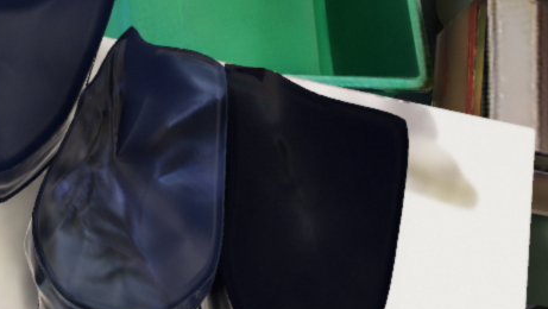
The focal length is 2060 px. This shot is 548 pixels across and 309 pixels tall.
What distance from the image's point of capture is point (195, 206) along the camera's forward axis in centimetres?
314.3

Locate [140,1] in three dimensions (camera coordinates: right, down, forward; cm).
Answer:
(-27.5, -31.5, 425.5)

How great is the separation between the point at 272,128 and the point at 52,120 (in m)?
0.349

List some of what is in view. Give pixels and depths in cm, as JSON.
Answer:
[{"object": "navy blue bag", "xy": [155, 163], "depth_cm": 313.7}]

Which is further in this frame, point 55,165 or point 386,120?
point 386,120

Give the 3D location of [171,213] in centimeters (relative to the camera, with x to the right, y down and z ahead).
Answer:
(-15.5, 8.9, 312.1)

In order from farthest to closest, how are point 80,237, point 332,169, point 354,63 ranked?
point 354,63
point 332,169
point 80,237

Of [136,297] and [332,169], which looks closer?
[136,297]

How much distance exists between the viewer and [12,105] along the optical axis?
319.2cm

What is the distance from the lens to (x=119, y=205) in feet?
10.164

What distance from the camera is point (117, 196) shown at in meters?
3.099

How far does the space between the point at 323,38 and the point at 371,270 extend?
44.87 inches

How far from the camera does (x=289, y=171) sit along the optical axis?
3262 mm

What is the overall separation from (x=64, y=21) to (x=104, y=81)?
0.204m

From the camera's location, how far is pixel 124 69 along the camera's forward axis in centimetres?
313.0

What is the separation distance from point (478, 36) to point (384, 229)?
74.9cm

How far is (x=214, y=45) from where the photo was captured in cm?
427.2

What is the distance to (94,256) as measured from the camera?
10.072 feet
